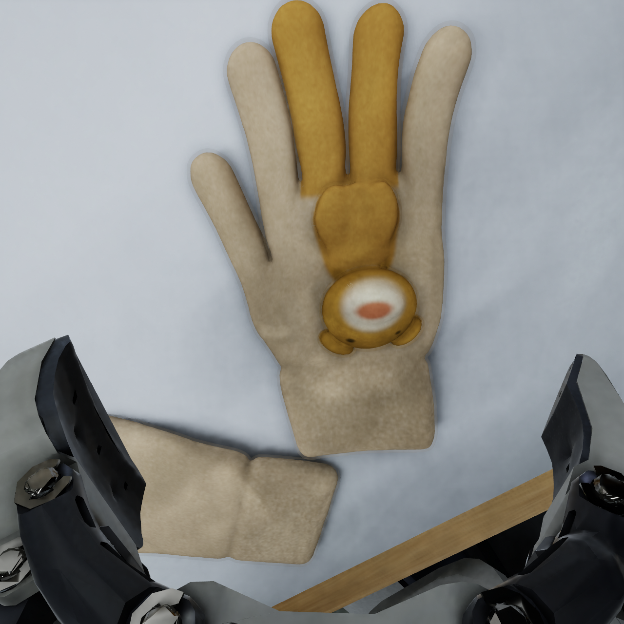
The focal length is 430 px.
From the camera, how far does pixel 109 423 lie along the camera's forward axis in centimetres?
11.7

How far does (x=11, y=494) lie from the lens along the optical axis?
7.6 centimetres

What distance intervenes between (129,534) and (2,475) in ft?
0.137

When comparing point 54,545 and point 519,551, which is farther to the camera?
point 519,551

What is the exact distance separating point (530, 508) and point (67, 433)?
29.7 centimetres

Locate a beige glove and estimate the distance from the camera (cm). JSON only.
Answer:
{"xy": [380, 193], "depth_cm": 16.6}

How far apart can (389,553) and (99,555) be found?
0.292 metres

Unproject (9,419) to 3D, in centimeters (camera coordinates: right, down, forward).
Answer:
(-5.4, 1.9, 7.7)

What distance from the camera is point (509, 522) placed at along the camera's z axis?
11.35 inches

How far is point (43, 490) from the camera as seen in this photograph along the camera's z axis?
69 millimetres

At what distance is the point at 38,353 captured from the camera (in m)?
0.089

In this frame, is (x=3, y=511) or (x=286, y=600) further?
(x=286, y=600)

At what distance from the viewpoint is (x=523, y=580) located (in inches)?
2.23

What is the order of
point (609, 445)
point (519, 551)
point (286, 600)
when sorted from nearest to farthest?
point (609, 445) → point (286, 600) → point (519, 551)

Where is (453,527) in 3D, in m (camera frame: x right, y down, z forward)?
(0.097, 0.148, 0.292)

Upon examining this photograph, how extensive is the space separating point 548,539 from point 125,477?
10.2 cm

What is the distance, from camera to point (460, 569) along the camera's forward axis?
33.7 cm

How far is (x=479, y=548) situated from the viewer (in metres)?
0.640
